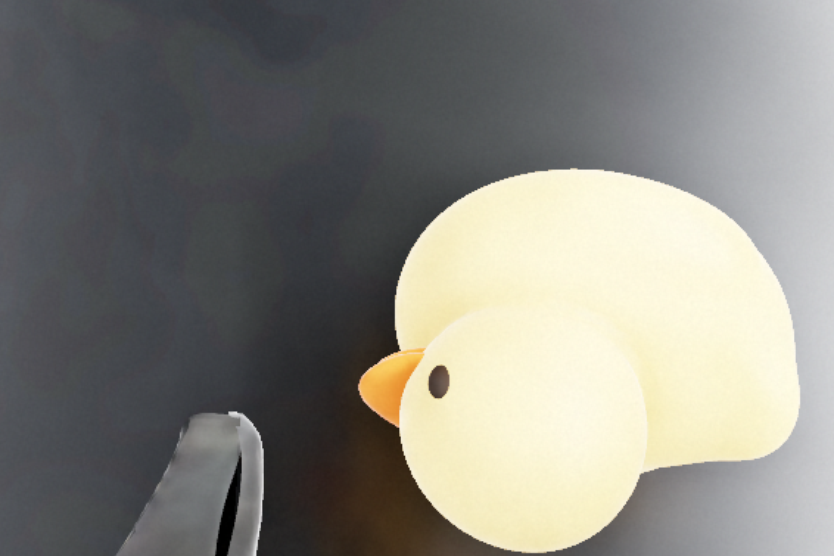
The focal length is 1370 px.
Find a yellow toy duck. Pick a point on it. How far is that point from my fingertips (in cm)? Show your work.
Where the fingertips would meet: pixel (694, 516), depth ≈ 11.8 cm
Yellow toy duck: pixel (522, 334), depth ≈ 15.5 cm
Ahead = object depth - fingertip depth = 15.5 - 11.8 = 3.7 cm
Right of the fingertips ≈ -0.7 cm
Down from the fingertips ≈ -1.1 cm
Straight-line distance = √(ahead² + right² + down²) = √(3.7² + (-0.7)² + (-1.1)²) = 3.9 cm
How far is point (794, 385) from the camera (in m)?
0.165
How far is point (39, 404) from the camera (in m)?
0.192
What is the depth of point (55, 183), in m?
0.207
